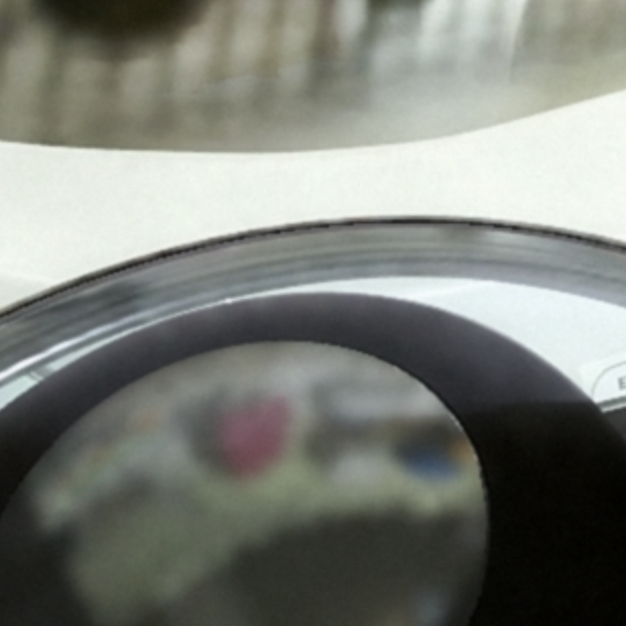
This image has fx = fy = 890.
1. whether point column 261, row 338 is farther from the viewer than point column 149, row 59
Write 1 for yes and 0 for no.
0
2. How much farther into the scene does point column 307, row 59 lie than point column 421, row 226? Write numbers in words.
forty-three centimetres
3. Could you estimate how far point column 346, row 86 is from the camera? Write numbers in words.
sixty-one centimetres
4. How far is point column 192, row 35 from where the picture was taken? Write numbers in words.
fifty-six centimetres
5. Give me the range from the camera to point column 29, row 35. Write numbers in words.
fifty-three centimetres
